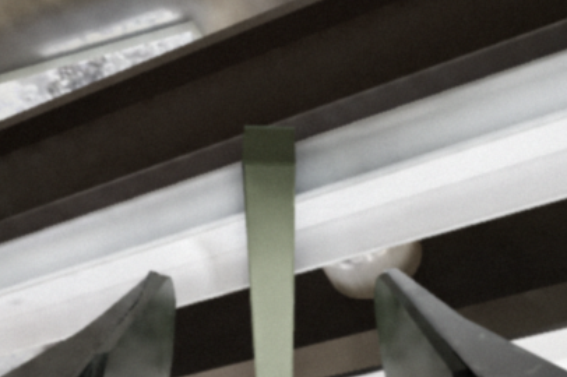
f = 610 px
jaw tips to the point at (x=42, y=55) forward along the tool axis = 22 cm
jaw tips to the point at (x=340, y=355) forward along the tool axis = 3 cm
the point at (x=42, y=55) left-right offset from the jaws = 13 cm left
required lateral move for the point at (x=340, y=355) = right
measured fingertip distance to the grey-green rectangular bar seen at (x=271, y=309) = 3 cm
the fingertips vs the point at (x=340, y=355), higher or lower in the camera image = higher
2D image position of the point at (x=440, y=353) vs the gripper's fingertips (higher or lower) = lower
